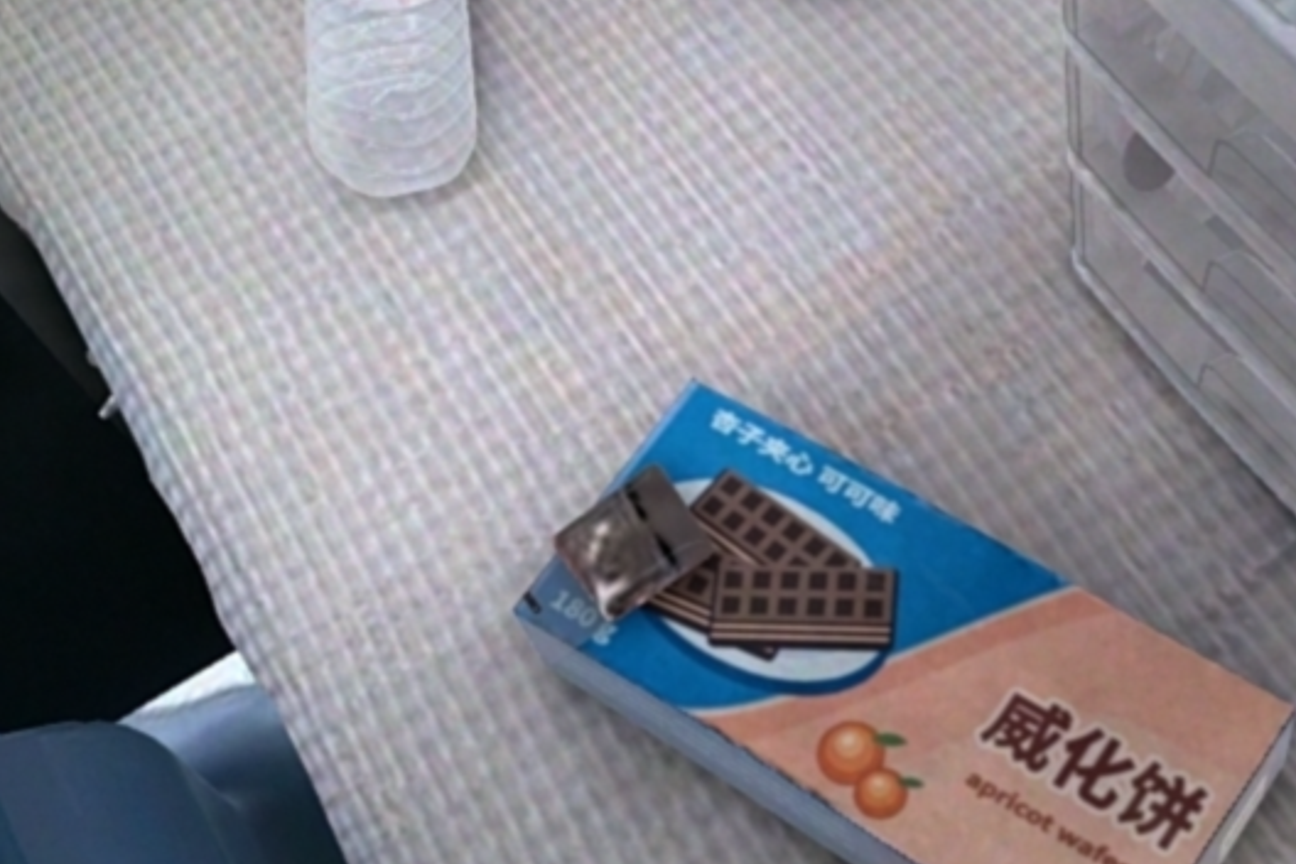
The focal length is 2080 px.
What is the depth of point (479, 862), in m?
0.641
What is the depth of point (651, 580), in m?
0.624
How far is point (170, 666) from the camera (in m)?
1.047
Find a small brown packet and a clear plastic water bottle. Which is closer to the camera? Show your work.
Small brown packet: at (617, 531), depth ≈ 63.3 cm
Clear plastic water bottle: at (369, 38), depth ≈ 74.6 cm
Comparison: 63.3 < 74.6
Closer: small brown packet
